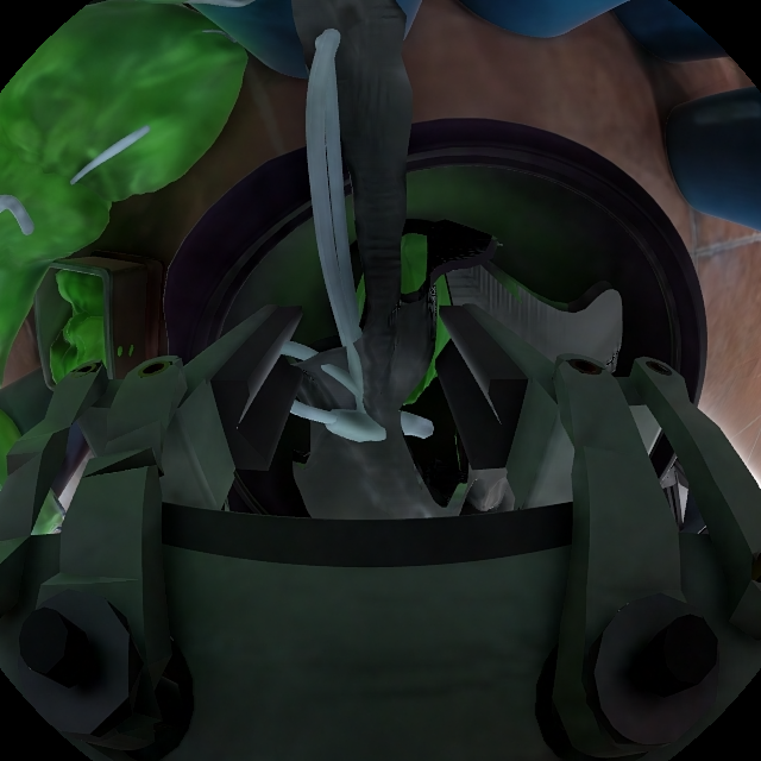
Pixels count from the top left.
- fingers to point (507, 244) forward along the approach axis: 0.190 m
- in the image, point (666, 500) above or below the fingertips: below
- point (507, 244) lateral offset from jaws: right by 0.121 m
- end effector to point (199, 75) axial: 0.201 m
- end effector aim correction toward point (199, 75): left by 0.166 m, up by 0.209 m
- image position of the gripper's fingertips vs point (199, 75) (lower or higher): lower
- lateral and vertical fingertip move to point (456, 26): right by 0.102 m, up by 0.315 m
